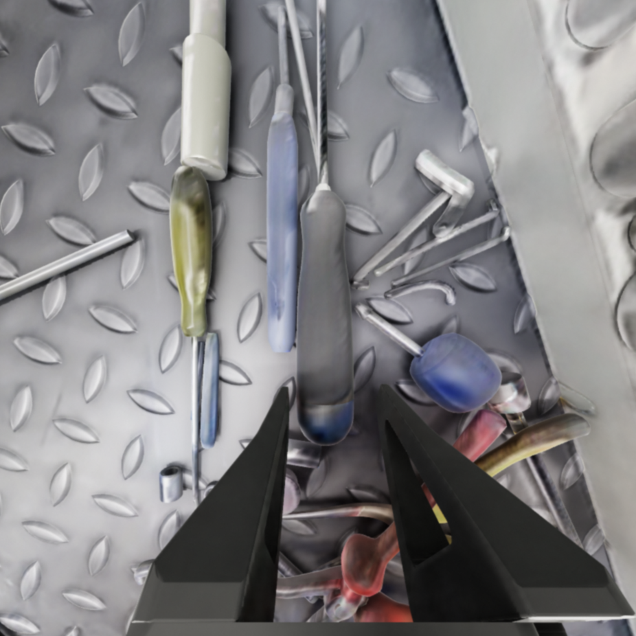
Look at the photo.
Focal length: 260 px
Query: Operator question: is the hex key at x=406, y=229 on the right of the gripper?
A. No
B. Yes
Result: B.
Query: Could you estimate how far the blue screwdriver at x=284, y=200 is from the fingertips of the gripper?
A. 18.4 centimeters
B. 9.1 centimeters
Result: B.
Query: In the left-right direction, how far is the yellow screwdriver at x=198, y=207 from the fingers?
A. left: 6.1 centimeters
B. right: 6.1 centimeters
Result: A.
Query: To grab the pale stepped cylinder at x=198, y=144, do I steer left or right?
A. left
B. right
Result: A.
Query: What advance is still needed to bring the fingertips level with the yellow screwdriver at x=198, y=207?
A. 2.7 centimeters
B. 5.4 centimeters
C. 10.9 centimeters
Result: B.
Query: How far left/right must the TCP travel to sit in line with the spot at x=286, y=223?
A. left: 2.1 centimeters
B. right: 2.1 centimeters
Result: A.
